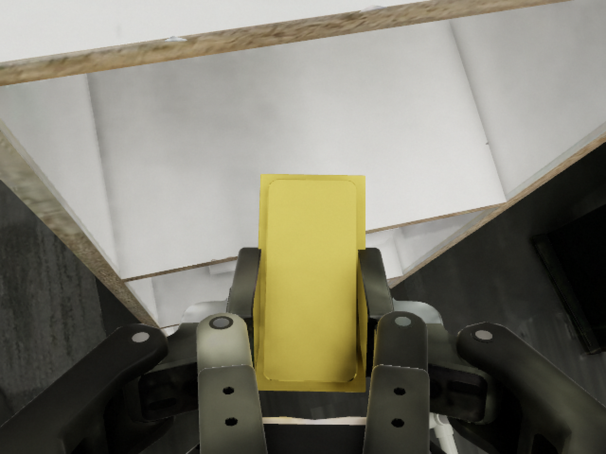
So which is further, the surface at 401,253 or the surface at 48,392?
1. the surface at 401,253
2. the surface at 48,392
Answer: 1
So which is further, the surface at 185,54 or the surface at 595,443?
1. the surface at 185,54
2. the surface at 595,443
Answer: 1
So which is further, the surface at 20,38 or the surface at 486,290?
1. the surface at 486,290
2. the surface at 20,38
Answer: 1
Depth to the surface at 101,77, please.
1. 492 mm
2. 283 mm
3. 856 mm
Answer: 1
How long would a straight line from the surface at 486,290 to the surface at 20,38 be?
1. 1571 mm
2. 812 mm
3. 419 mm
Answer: 1
